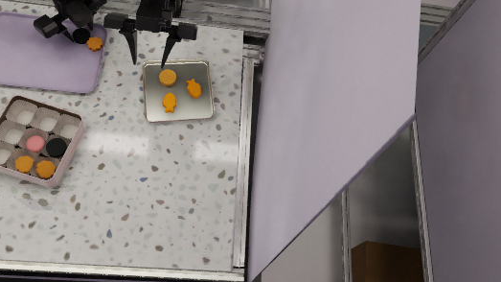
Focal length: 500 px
Along the viewing direction, how far away is the silver metal tray at (196, 66)? Report lengths in feet. -> 4.6 ft
Can you estimate how far the purple tray at (9, 32) is from the pink box at (59, 170)? Report lengths in feet. -> 1.4 ft
How broad is the silver metal tray at (196, 66)? Report lengths in feet. -> 0.6 ft
